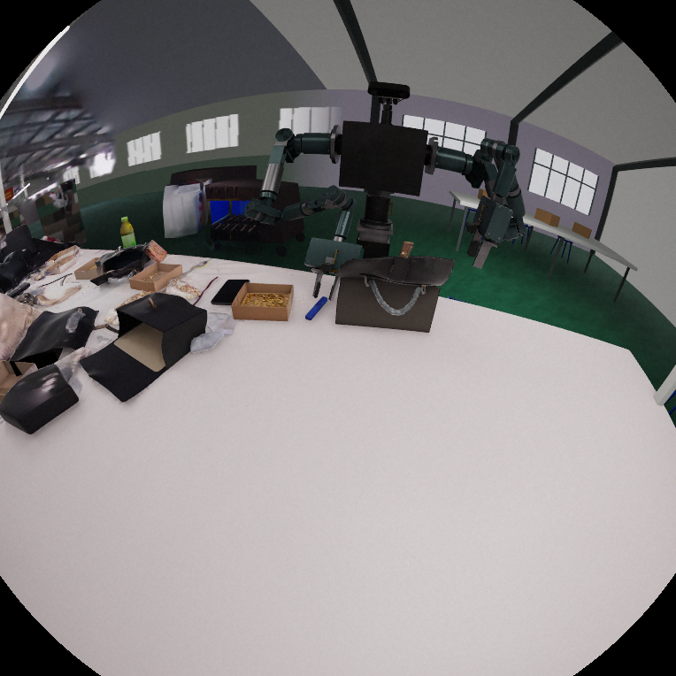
Input: What depth does the camera see the spot at column 347, row 506 at?
A. 64.7 centimeters
B. 35.9 centimeters
C. 116.4 centimeters
Output: B.
Input: which one is more distant the dark handbag at column 366, row 290 or the spot at column 260, row 607
A. the spot at column 260, row 607
B. the dark handbag at column 366, row 290
Output: B.
Input: Give me the depth of the spot at column 430, row 533.
A. 15.9 centimeters
B. 7.8 centimeters
C. 32.3 centimeters
D. 3.8 centimeters
Output: C.
Input: How far away does the spot at column 250, row 429 sit from the point where this was shot?
A. 18.5 centimeters
B. 45.4 centimeters
C. 29.0 centimeters
D. 71.1 centimeters
Output: B.
Input: How far into the scene is the spot at column 344, row 462, counting from the camera?
A. 41.9 centimeters
B. 61.2 centimeters
Output: A.
Input: In this picture, how far from the camera is the spot at column 374, row 203?
A. 54.0 centimeters
B. 103.3 centimeters
Output: B.
